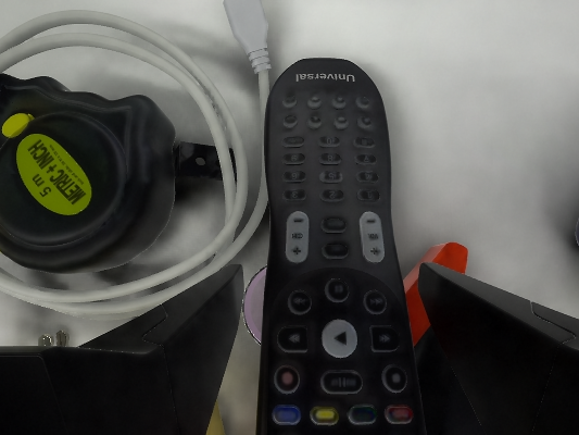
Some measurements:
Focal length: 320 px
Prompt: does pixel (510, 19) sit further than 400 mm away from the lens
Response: No.

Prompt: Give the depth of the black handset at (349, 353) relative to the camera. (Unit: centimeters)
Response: Approx. 9.1 cm.

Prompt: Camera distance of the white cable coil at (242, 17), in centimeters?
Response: Approx. 13.7 cm.

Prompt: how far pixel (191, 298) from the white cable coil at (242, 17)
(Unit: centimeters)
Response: Approx. 12.1 cm.

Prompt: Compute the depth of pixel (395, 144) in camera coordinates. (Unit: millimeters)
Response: Approx. 146 mm.

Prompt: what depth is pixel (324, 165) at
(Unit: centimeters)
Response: Approx. 11.5 cm.

